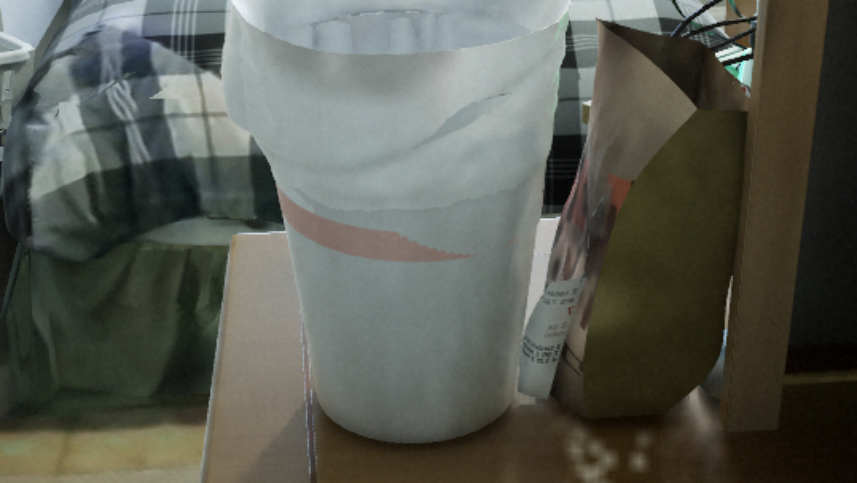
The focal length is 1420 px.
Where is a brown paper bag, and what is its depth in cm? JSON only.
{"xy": [652, 223], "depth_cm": 102.2}
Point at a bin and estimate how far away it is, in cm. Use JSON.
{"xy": [408, 101], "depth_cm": 92.8}
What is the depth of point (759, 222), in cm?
100.8
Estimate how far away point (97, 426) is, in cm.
265.4
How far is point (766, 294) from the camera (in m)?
1.037
